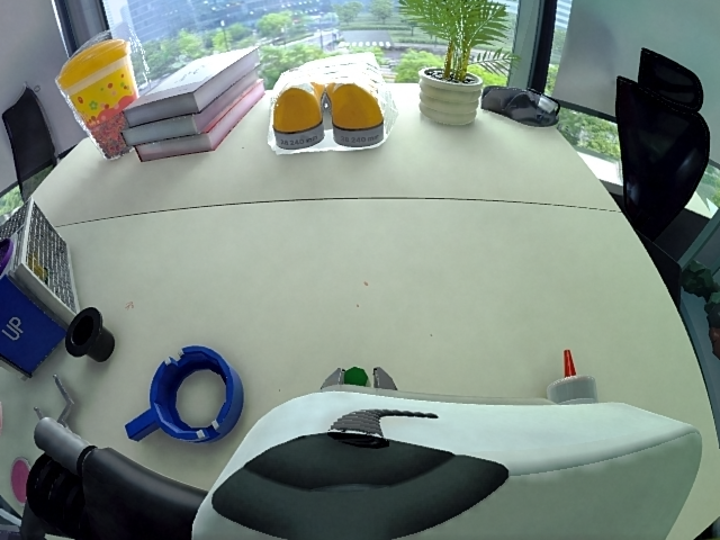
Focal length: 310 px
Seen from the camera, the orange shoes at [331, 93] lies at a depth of 328 mm.
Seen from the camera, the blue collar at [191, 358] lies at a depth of 206 mm.
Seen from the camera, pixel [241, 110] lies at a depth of 486 mm.
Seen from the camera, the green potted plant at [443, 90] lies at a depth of 392 mm.
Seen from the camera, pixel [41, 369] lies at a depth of 195 mm.
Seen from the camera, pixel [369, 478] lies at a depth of 15 mm.
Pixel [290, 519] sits 13 mm from the camera.
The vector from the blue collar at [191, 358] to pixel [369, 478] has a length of 237 mm.
